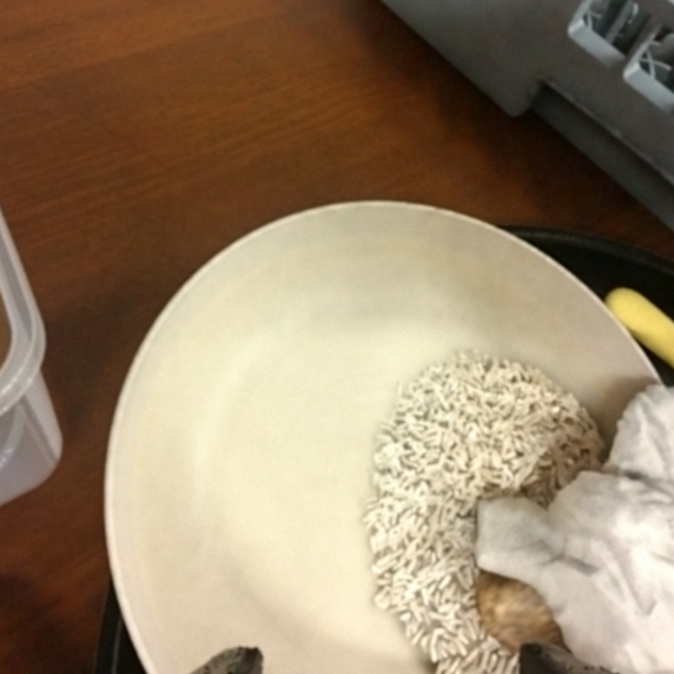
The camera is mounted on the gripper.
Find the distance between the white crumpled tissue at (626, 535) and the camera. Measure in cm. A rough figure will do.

18

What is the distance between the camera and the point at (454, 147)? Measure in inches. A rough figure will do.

14

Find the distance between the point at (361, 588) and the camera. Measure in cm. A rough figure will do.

21

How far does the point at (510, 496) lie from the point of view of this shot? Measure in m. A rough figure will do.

0.22

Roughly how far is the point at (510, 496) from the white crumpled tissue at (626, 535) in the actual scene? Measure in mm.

48

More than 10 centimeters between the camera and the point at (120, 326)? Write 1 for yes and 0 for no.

1

